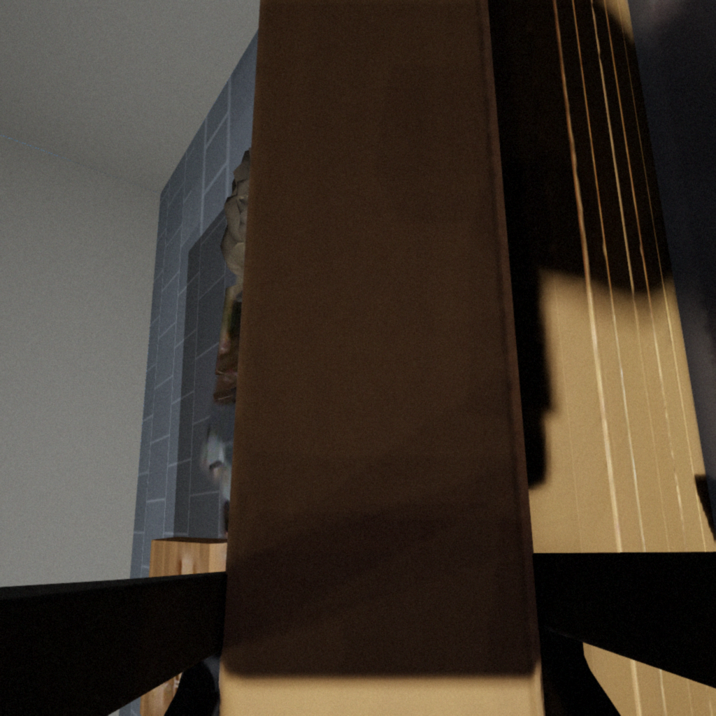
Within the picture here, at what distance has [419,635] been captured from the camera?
0.200ft

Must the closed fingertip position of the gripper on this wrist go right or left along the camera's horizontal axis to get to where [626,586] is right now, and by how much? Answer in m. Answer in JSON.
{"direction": "right", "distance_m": 0.024}

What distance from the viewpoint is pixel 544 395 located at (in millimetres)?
103

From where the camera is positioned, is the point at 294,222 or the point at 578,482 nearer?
the point at 294,222

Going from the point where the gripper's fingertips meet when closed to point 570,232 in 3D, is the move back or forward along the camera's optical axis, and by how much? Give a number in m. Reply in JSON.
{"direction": "forward", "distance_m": 0.044}

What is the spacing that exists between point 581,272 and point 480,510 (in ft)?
0.282

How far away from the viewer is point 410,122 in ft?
0.260

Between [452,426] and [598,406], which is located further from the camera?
[598,406]

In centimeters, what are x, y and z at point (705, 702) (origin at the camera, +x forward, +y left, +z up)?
(12.9, -10.4, -10.3)

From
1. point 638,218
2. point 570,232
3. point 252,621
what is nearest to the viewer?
point 252,621

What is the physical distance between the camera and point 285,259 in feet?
0.241

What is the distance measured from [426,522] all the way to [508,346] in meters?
0.031

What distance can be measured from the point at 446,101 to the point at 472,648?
0.090m

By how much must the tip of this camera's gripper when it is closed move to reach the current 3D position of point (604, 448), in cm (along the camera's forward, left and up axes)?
(3.5, -6.0, 2.0)

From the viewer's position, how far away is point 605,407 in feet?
0.384

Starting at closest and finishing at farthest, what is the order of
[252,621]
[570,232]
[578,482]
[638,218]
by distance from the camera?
[252,621] → [578,482] → [570,232] → [638,218]

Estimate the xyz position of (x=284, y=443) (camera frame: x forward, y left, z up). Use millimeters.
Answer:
(67, 11, -13)

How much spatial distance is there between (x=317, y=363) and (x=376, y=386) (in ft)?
0.033

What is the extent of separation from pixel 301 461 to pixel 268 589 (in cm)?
1.8

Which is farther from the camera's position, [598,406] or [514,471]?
[598,406]

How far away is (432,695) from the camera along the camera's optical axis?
0.059m

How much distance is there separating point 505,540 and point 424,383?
1.02 inches

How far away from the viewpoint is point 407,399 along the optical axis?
0.224 feet

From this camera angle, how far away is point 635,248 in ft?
0.522

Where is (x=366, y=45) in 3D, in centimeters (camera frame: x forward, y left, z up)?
(8.3, -0.2, 6.0)

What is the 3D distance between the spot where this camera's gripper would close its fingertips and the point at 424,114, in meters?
0.089

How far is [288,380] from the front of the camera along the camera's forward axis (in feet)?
0.226
